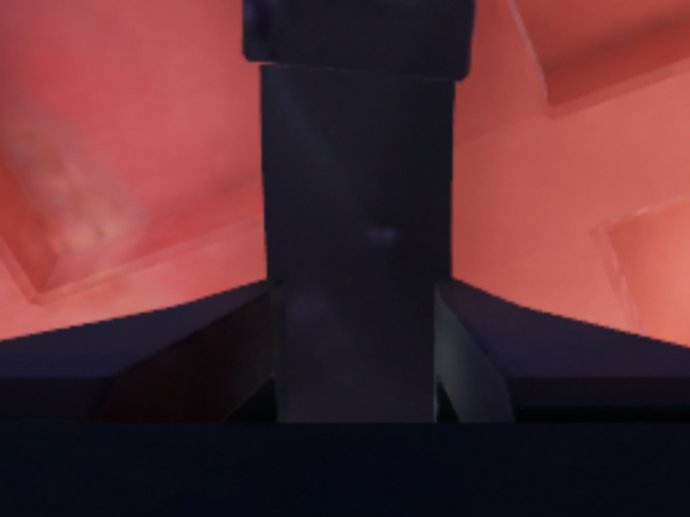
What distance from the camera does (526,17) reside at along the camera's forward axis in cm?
15.4

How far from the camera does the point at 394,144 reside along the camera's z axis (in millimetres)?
136

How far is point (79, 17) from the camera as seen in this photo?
0.158 m

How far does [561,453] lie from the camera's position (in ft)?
0.227

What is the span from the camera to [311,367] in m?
0.153

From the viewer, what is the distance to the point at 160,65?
161 mm

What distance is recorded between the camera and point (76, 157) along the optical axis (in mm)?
168

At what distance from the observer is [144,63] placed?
16.1 centimetres

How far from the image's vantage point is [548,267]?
0.520 ft
